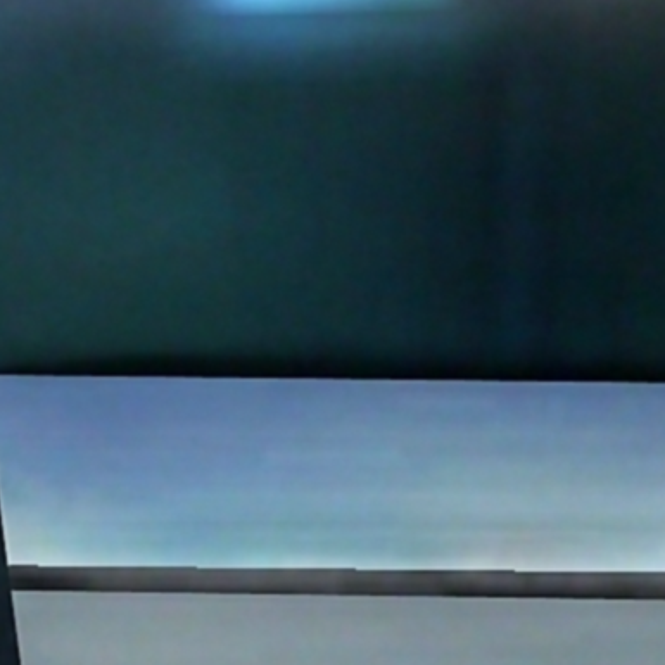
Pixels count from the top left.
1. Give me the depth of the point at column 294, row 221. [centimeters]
It's roughly 11.0 centimetres from the lens.
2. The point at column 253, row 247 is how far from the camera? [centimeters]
About 11.2 centimetres from the camera.
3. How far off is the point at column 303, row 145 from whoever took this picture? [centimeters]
It's 10.7 centimetres away.
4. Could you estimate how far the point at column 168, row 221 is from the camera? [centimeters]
The camera is 11.1 centimetres from the point at column 168, row 221.
